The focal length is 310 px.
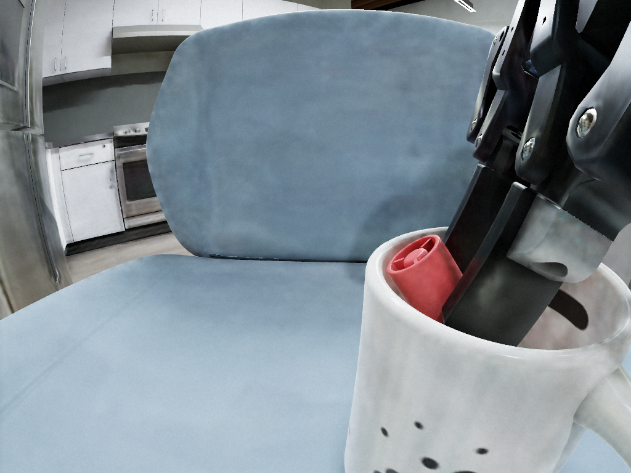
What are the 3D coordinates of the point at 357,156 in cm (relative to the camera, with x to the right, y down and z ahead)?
(4.6, -8.9, 33.7)

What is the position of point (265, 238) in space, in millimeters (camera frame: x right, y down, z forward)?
(-58, 3, 360)

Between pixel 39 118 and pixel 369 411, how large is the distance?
157.1cm

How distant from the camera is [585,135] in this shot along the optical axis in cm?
3.1

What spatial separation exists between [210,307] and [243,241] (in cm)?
12.9

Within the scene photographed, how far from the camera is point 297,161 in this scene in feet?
1.126

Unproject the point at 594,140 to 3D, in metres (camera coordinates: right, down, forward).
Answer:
(0.037, -0.013, 0.028)

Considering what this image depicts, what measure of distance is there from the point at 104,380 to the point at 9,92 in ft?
3.271

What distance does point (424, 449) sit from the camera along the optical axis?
6.1 centimetres

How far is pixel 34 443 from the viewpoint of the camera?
8.8 centimetres

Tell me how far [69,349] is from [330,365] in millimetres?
180

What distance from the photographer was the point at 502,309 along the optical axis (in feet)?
0.202

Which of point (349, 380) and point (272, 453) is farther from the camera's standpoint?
point (349, 380)

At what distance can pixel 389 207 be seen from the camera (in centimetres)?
34.0

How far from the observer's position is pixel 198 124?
340mm

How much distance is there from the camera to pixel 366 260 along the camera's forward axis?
0.354 meters

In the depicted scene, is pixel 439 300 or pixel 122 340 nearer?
pixel 439 300

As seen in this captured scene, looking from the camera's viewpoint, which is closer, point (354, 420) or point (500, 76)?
point (500, 76)

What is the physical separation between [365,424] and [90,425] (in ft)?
0.483

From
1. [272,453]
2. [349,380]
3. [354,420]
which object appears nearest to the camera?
[354,420]

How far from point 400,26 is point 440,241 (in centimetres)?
36.7

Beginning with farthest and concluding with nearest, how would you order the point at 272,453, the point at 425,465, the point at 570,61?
the point at 272,453 > the point at 425,465 > the point at 570,61

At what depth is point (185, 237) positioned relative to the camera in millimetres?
363
